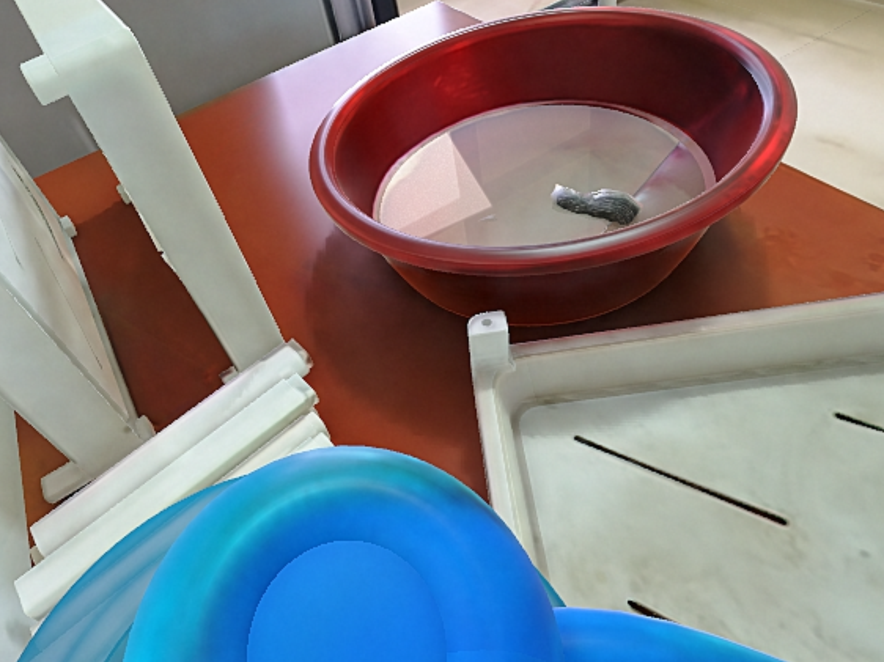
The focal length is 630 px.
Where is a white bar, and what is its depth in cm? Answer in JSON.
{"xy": [216, 404], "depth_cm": 48.2}
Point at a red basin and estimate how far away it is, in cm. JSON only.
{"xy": [439, 115], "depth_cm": 66.6}
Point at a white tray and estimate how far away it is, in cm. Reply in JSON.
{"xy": [76, 43], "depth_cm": 33.7}
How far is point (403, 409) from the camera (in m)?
0.488
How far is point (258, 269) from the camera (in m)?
0.640
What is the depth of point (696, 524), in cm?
37.6
